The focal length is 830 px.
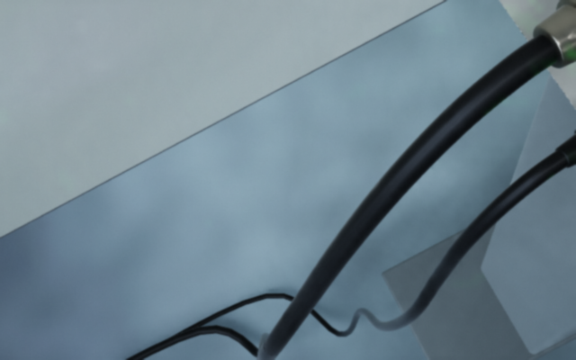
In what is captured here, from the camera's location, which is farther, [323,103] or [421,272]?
[323,103]

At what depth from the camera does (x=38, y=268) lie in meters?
0.997

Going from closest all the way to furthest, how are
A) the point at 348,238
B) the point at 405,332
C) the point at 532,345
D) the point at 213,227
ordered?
the point at 348,238 < the point at 532,345 < the point at 405,332 < the point at 213,227

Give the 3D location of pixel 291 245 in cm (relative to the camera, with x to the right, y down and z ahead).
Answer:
(0.4, 7.6, 95.8)

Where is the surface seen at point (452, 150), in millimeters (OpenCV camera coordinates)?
(191, -34, 961)

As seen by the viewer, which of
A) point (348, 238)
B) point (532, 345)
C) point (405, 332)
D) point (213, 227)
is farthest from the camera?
point (213, 227)

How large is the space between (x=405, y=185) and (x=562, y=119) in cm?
18.4

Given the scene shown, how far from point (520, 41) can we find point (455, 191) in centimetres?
20.0

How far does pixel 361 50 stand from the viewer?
3.323 feet

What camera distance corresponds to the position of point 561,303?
2.049 feet

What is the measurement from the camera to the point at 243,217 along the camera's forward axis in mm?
976

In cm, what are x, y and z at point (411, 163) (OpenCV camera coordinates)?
(3.9, -0.5, 25.8)

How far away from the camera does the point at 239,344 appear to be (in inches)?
36.83

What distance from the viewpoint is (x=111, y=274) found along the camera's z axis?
981 millimetres

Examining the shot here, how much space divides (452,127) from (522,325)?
642mm

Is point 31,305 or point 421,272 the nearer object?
point 421,272

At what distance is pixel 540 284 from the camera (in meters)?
0.661

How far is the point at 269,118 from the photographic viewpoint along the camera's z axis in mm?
1006

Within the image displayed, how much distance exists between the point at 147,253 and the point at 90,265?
0.232 ft

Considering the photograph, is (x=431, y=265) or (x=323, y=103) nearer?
(x=431, y=265)

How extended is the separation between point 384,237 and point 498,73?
71.7 centimetres

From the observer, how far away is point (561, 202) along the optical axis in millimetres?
492

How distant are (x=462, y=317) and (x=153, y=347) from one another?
347 millimetres
